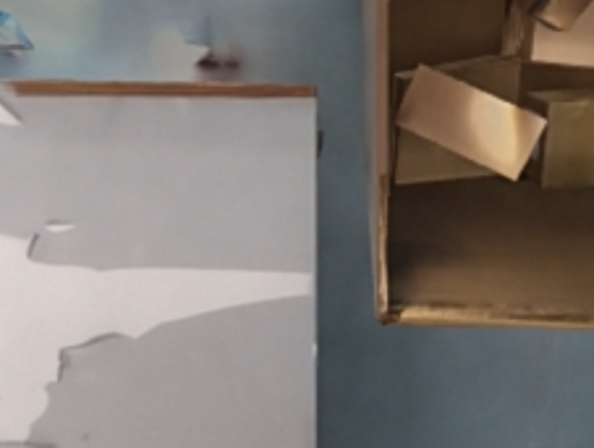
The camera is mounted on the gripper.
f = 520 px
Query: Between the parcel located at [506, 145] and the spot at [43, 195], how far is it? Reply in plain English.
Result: Close to 20.6 in.
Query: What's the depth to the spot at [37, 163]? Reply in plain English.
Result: 20.0 in, roughly.
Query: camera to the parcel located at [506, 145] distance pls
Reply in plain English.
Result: It's roughly 24.8 in from the lens.
